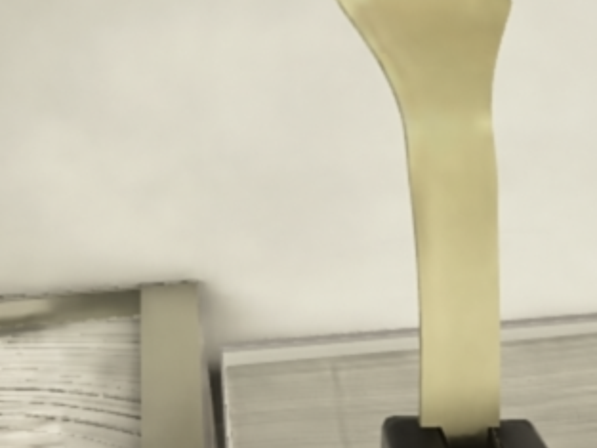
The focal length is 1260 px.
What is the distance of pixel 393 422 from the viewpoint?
162 millimetres

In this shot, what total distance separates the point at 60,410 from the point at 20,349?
34mm

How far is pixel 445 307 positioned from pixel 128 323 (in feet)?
1.123

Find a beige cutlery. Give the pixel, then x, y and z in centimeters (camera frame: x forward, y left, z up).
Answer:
[460, 18], at (17.0, -2.2, 2.8)

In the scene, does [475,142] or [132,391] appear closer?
[475,142]

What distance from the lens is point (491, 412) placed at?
162mm

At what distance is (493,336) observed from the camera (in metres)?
0.162

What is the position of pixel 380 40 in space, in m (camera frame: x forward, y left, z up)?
(0.166, -0.011, 0.024)

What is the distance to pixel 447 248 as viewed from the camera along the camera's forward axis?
16.0 centimetres

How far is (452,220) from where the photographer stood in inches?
6.31

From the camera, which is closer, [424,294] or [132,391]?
[424,294]

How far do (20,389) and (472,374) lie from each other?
1.105 feet

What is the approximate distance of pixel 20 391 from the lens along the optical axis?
0.469 meters

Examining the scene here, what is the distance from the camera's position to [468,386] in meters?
0.161

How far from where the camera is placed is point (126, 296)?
1.629 feet

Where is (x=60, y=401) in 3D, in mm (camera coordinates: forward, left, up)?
(466, 89, -66)
